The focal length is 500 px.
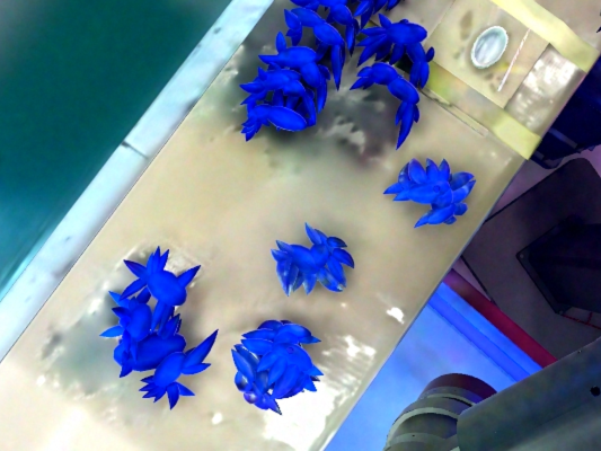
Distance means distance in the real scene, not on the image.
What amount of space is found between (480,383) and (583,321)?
110.8cm

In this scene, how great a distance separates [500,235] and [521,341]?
1.549 feet

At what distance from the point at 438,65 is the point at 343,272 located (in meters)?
0.238

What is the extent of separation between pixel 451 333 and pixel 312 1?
2.070ft

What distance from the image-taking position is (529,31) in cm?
52.6

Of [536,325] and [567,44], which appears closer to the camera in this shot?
[567,44]

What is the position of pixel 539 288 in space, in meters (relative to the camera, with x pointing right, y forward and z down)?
(0.623, 1.306, 0.163)

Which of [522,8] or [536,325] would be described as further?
[536,325]

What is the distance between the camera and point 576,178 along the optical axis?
52.15 inches

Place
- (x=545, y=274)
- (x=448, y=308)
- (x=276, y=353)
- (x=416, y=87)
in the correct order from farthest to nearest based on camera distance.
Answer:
(x=545, y=274) > (x=448, y=308) > (x=416, y=87) > (x=276, y=353)

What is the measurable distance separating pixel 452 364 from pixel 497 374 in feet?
0.272

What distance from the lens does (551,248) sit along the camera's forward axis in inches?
48.78

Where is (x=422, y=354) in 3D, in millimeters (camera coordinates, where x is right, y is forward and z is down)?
(216, 891, 229)

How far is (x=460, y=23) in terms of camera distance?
1.731ft

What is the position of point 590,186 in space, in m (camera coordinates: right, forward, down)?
(0.766, 1.325, -0.103)

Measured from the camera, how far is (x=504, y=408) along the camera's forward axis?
0.258m

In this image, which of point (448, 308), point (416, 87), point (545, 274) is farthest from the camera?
point (545, 274)

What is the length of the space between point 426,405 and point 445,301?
40.0 cm

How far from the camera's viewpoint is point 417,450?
299 millimetres

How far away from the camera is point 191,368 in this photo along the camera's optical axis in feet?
1.558

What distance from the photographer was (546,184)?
1323 mm

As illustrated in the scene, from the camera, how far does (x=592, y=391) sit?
0.745 ft
